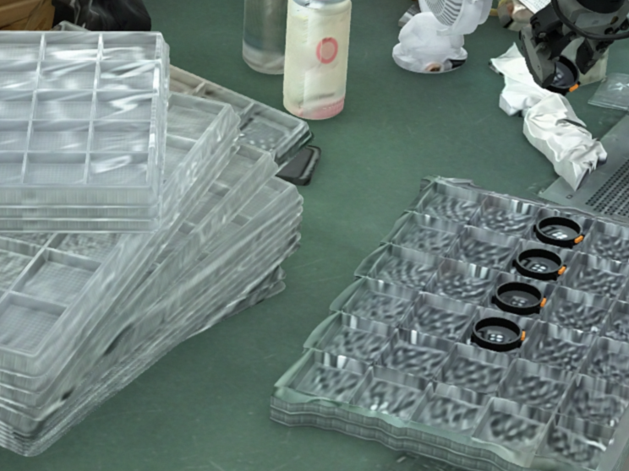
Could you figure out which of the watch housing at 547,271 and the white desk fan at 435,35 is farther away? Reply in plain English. It's the white desk fan.
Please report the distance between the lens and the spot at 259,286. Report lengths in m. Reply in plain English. About 2.31 m from the camera.
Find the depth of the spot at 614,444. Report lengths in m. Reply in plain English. That's 2.09 m.
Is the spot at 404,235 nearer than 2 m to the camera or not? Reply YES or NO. NO
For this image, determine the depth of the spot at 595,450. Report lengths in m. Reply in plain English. About 2.10 m from the camera.
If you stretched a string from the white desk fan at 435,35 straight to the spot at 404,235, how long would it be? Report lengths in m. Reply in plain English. Approximately 0.41 m.
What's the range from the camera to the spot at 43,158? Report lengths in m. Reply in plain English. Looks like 2.12 m.
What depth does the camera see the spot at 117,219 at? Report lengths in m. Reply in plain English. About 2.09 m from the camera.
